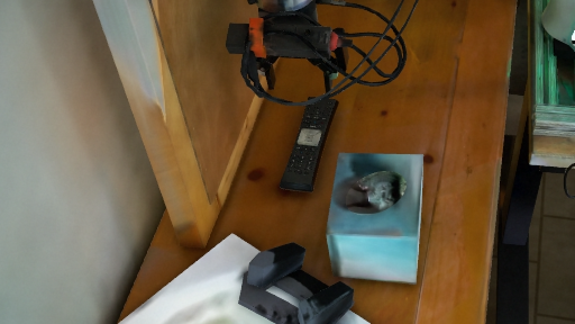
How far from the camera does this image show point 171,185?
1.088 meters

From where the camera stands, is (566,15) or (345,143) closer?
(345,143)

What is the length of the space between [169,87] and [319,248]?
0.340 meters

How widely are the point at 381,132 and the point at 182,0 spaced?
448 millimetres

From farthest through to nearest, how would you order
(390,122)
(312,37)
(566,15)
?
(566,15)
(390,122)
(312,37)

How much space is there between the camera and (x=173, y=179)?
1.077m

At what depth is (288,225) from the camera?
47.48 inches

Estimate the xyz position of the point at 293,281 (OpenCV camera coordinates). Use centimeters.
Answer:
(0.8, 16.3, 111.0)

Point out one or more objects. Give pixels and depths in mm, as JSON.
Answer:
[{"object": "black remote", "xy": [307, 137], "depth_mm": 1277}, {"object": "blue tissue box", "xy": [372, 215], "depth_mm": 1036}]

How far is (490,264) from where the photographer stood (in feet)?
3.691

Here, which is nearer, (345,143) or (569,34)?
(345,143)

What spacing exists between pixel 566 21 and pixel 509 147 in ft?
2.592

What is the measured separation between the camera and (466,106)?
132.4 cm

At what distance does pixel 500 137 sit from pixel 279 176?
1.148 ft

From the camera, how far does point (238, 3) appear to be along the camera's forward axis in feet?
3.910

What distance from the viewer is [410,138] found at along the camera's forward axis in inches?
50.83

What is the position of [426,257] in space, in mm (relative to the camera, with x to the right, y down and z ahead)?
(194, 133, 1144)

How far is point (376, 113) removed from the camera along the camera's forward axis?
133.6cm
